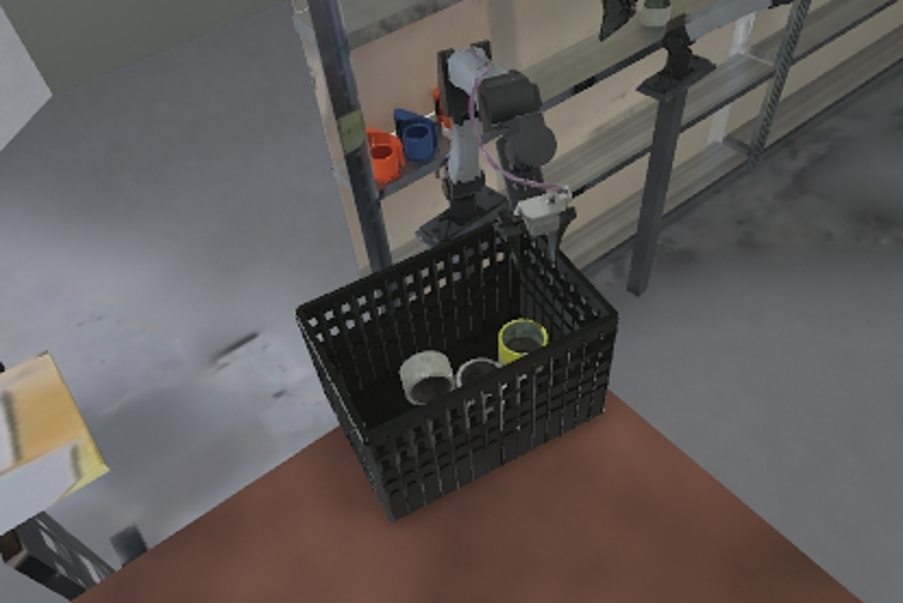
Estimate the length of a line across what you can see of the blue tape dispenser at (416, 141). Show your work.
Actual size ≈ 12.7 cm
Edges: (414, 113), (419, 160)
Apparent size = √((419 − 414)² + (160 − 113)²) = 47 px
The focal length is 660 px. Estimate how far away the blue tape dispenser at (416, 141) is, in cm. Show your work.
Depth = focal length × actual size ÷ apparent size = 660 × 12.7 ÷ 47 = 178.3 cm
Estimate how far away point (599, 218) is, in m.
2.643
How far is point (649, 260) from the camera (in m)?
2.326
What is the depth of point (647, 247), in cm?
225.6
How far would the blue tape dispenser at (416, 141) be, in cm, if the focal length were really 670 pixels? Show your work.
Depth = focal length × actual size ÷ apparent size = 670 × 12.7 ÷ 47 = 181.0 cm
